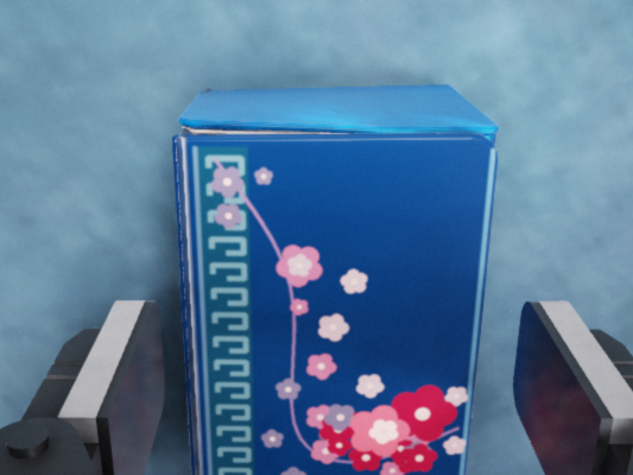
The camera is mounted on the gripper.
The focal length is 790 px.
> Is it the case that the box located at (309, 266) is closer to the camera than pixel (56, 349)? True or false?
true
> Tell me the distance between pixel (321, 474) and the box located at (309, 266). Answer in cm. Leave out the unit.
4.4
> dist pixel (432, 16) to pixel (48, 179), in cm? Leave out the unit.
8.8
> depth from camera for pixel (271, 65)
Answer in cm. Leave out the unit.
16.3
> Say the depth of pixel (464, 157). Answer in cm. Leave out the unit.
12.9
